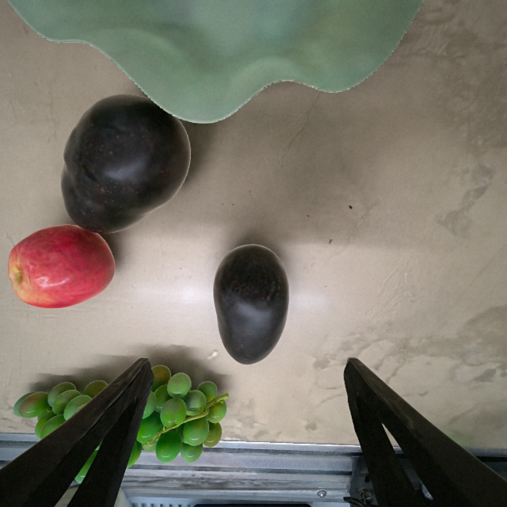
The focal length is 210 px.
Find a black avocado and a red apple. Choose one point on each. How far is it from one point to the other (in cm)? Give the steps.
Black avocado: pixel (241, 329), depth ≈ 13.8 cm
Red apple: pixel (60, 254), depth ≈ 12.8 cm
Difference across the image ≈ 12.0 cm
Depth difference = 13.8 − 12.8 = 1.0 cm
Total distance = √(difference across the image² + depth difference²) = √(12.0² + 1.0²) = 12.0 cm
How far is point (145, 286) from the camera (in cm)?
18.3
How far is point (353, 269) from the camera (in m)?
0.182
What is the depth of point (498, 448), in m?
0.238
